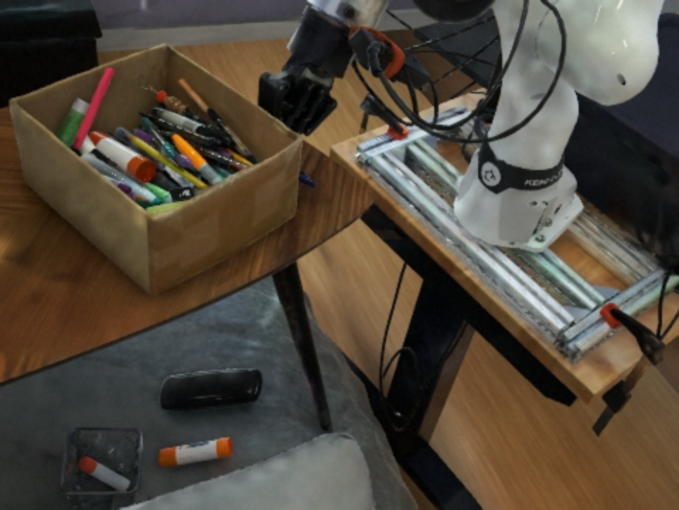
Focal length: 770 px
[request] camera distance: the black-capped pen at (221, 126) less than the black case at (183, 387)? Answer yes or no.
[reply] Yes
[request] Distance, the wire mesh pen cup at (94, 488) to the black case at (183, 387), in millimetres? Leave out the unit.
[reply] 195
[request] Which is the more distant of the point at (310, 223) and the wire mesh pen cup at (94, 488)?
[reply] wire mesh pen cup at (94, 488)
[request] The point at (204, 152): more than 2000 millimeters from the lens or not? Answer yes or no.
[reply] No
